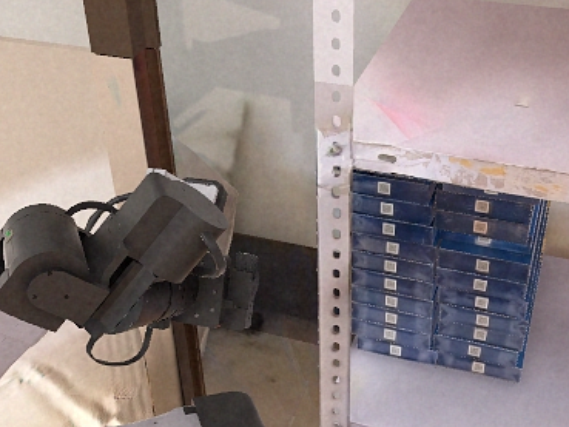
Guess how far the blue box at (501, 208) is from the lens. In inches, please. 35.4 inches.
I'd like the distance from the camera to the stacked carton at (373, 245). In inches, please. 38.8 inches.
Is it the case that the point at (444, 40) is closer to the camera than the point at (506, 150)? No.
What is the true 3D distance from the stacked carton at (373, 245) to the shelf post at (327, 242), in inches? 5.8 inches.
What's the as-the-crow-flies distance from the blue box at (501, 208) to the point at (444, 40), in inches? 8.3 inches.
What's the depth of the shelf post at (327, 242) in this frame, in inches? 33.5 inches.
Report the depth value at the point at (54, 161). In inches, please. 34.0 inches.
